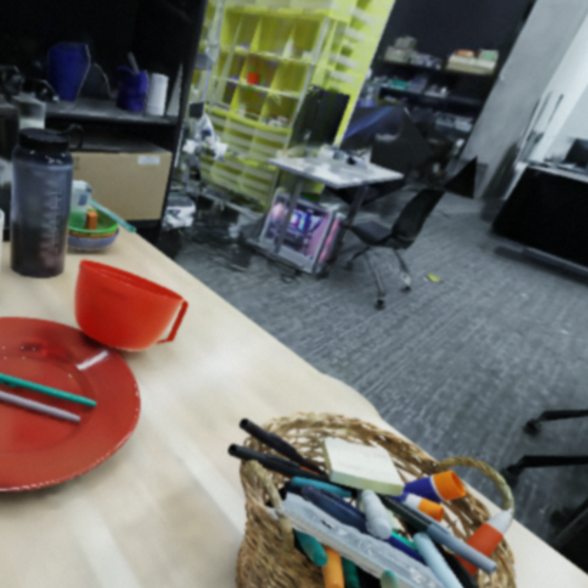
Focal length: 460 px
Give the 3D distance separating the dark water bottle at <43, 202> and the red container at <141, 314>. A rough figure will do.
26 cm

How distant is the spot at pixel <158, 291> from the spot at pixel <30, 177>? A rough figure will do.
24 cm

Between the dark water bottle at <43, 202> and the red container at <141, 314>, what's closest to the camera?
The red container

Please report the distance between the lens and the spot at pixel <560, 560>. A rough figure will do.
53 cm

What is the depth value of the spot at pixel <207, 402>? A rough figure will do.
53 cm

Is the spot at pixel <91, 286> farther from the camera than the spot at pixel <297, 400>?
No

Estimate the distance that separates the spot at pixel <297, 400> and the spot at pixel <91, 286>. A rough figure will do.
30 cm

